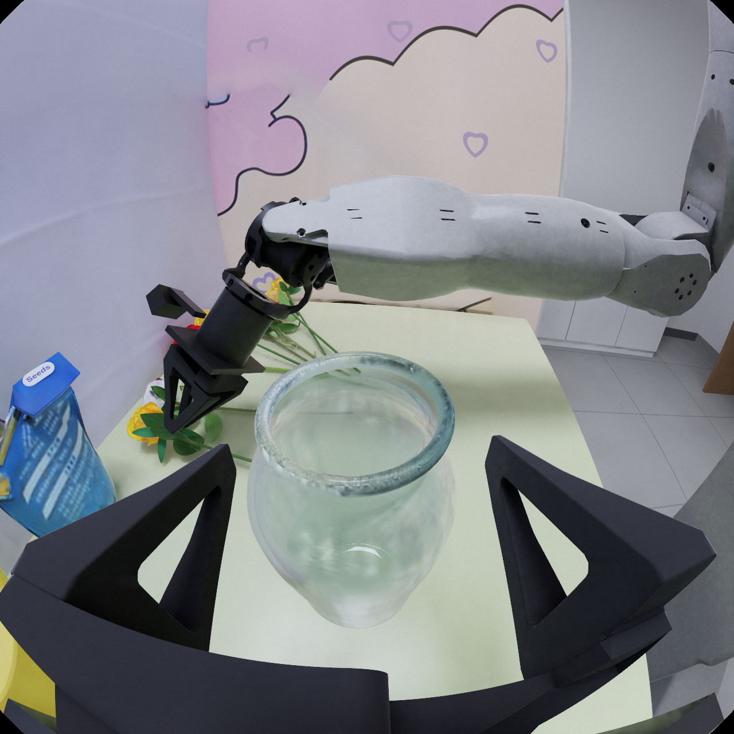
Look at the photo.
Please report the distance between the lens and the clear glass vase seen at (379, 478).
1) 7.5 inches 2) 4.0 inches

2) 4.0 inches

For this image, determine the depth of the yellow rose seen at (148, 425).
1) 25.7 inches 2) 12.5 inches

2) 12.5 inches

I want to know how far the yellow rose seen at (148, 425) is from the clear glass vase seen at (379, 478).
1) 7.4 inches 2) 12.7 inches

2) 12.7 inches

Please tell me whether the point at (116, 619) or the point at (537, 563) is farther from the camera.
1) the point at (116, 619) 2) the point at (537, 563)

2) the point at (537, 563)

